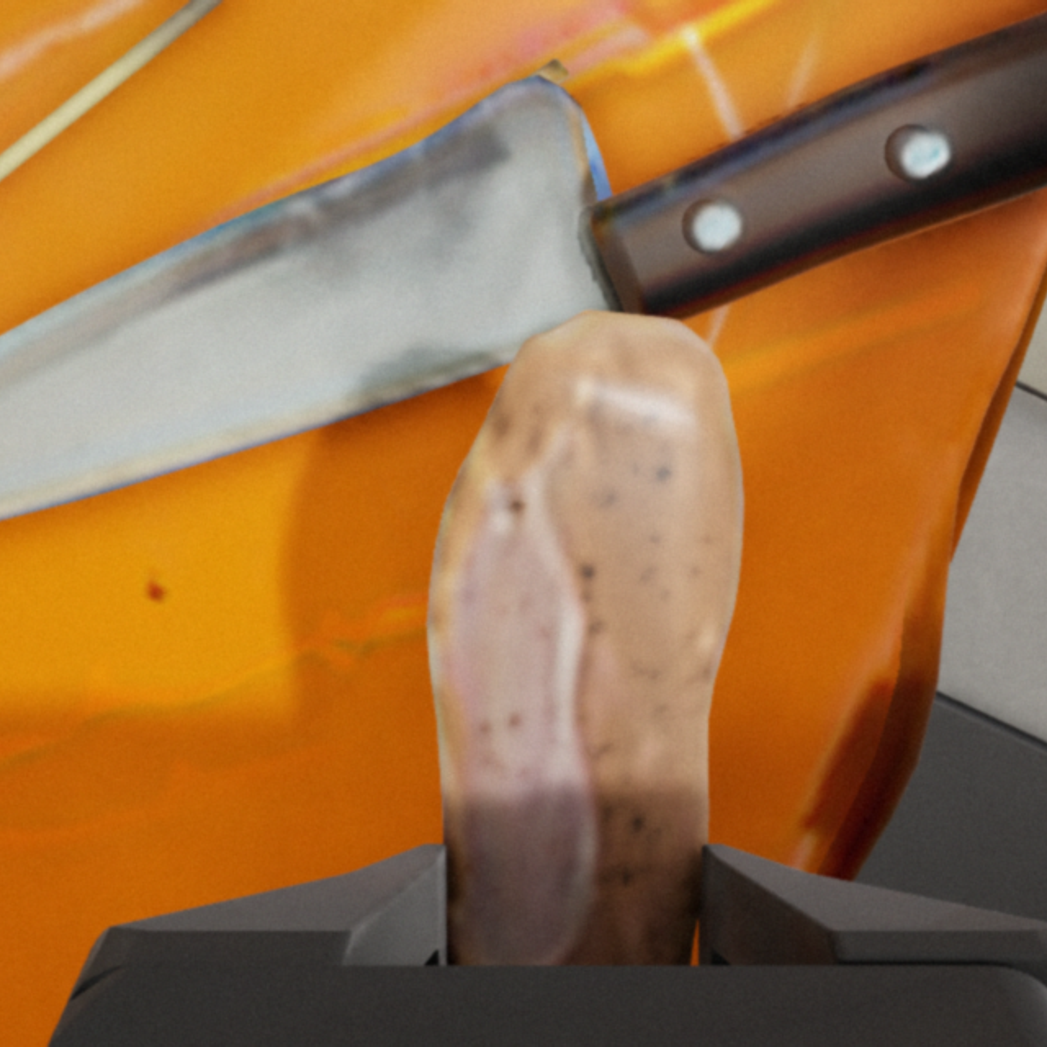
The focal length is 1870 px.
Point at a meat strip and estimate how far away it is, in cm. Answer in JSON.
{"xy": [588, 663], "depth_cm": 20.4}
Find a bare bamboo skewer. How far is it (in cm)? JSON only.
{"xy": [82, 107], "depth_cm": 27.5}
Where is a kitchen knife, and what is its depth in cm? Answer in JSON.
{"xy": [489, 202], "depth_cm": 27.4}
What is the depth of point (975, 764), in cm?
83.7
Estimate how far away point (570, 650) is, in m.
0.203
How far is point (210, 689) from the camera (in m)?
0.292
